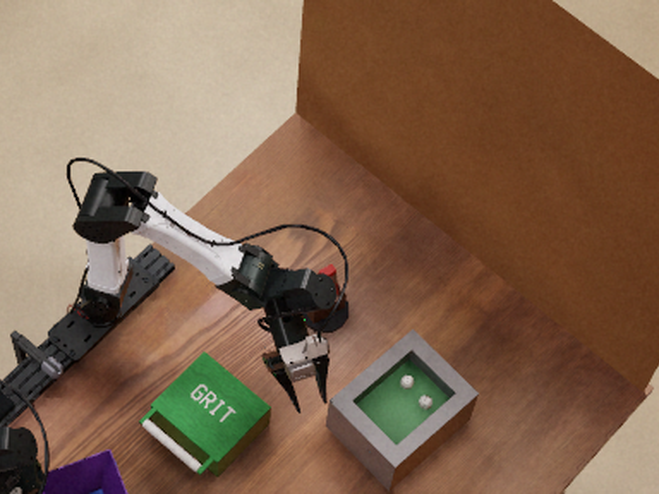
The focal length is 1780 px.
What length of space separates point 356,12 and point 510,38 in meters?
0.358

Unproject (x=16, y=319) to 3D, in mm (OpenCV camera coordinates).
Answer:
(-680, 158, 3866)

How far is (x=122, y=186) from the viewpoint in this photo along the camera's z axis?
268.2 cm

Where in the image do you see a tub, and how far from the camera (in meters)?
(359, 410), 2.891 meters

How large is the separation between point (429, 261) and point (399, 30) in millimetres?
513

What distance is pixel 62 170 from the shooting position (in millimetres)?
4039

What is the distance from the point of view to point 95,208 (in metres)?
2.687

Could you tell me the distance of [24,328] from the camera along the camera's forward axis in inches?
151.87

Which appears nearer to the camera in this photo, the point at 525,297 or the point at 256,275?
the point at 256,275

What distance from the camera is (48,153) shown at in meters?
4.057

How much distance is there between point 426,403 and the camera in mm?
2923

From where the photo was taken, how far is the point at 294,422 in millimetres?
3000

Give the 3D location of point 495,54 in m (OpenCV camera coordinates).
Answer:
(0.247, -0.288, 2.649)

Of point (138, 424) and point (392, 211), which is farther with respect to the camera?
point (392, 211)

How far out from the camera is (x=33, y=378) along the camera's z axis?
2991 mm

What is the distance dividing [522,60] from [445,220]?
0.588 meters

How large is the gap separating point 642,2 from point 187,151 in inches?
46.54
